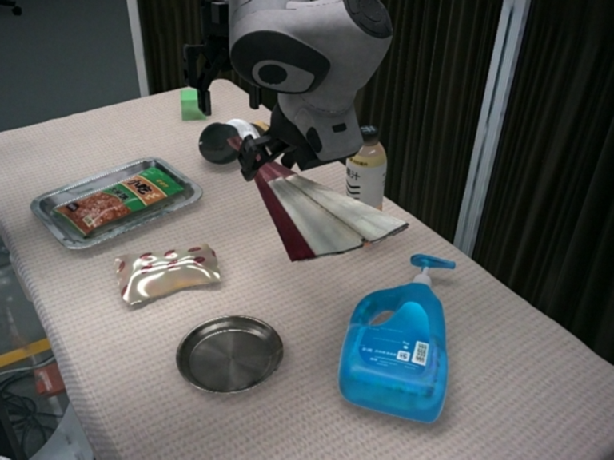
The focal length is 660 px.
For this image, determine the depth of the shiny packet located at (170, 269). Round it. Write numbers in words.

Ninety-nine centimetres.

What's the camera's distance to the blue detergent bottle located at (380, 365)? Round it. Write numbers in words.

Eighty centimetres.

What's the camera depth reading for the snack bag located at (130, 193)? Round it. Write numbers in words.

One hundred fifteen centimetres.

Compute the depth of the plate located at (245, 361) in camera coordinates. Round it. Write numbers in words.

Eighty-nine centimetres.

